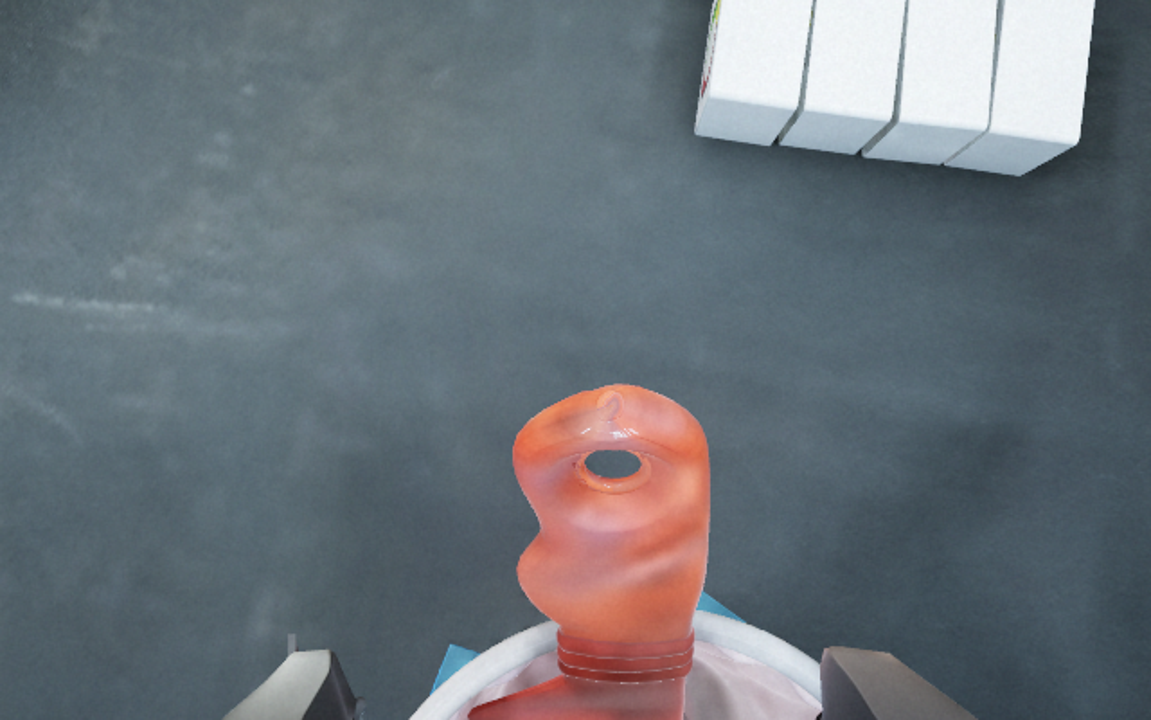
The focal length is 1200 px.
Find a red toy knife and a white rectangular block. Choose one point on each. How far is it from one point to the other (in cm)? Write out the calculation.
Red toy knife: pixel (648, 562), depth: about 17.4 cm
White rectangular block: pixel (745, 103), depth: about 29.0 cm
Difference across the image: about 9.6 cm
Depth difference = 29.0 - 17.4 = 11.6 cm
Total distance = sqrt(difference across the image^2 + depth difference^2) = sqrt(9.6^2 + 11.6^2) = 15.1 cm
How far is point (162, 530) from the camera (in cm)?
31.5
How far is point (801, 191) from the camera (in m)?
0.324
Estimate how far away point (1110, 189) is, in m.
0.325
